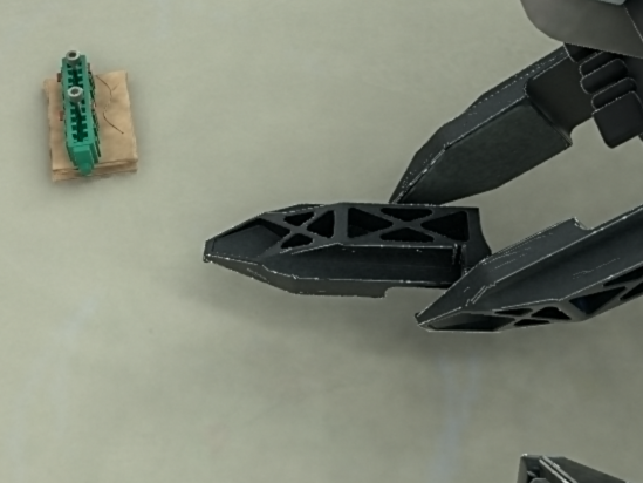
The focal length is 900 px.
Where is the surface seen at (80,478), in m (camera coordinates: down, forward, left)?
(0.068, 0.256, 0.069)

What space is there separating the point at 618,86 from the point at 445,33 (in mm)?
170

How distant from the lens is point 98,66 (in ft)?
1.153

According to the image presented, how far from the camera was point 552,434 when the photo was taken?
0.267 meters

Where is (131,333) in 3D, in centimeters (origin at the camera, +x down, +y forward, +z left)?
(2.9, 28.4, 6.0)

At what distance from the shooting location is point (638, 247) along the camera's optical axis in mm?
213

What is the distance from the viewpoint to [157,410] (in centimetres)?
26.9

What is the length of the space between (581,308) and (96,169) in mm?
175

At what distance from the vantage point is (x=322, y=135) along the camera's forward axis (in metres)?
0.332

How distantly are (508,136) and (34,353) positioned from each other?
157 mm

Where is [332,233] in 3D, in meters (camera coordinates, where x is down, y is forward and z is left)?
(-0.002, 0.262, -0.003)

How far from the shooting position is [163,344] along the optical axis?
0.924 feet

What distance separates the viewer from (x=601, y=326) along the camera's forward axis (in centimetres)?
28.8

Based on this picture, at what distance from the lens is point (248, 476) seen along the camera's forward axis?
0.847 feet

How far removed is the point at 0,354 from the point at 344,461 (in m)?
0.112

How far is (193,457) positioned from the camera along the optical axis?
26.1 centimetres

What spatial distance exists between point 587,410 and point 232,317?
4.31 inches

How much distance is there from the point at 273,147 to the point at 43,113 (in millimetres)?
90

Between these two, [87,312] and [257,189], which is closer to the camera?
[87,312]
